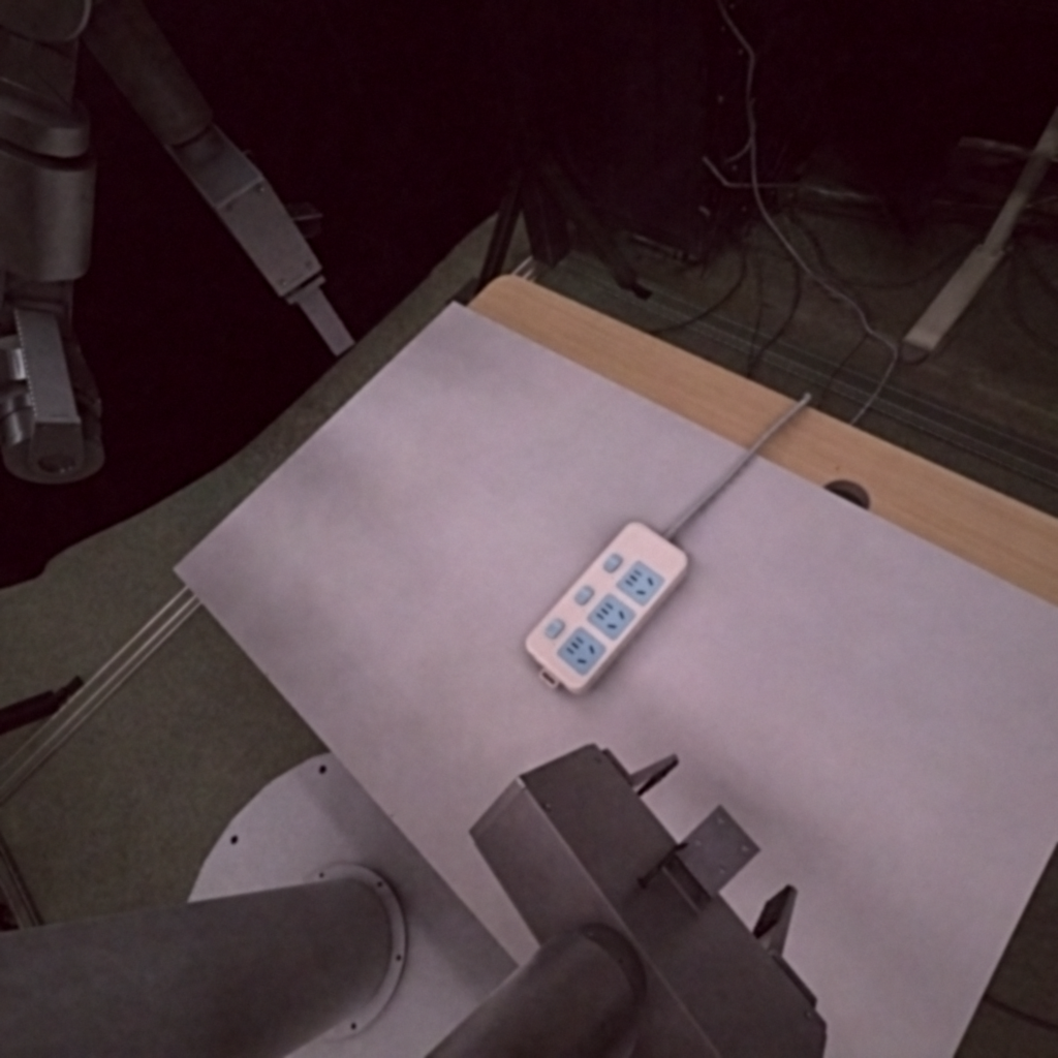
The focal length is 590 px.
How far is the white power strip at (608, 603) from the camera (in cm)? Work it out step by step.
Physical size ≈ 7.2 cm
Edges: (579, 578), (639, 629)
Size in pixels = √((639 − 579)² + (629 − 578)²) = 79 px
Distance from the camera = focal length × physical size / size in pixels = 590 × 7.2 / 79 = 53.8 cm
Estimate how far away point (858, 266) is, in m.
1.499
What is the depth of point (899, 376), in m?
1.337
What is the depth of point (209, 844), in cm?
118.4
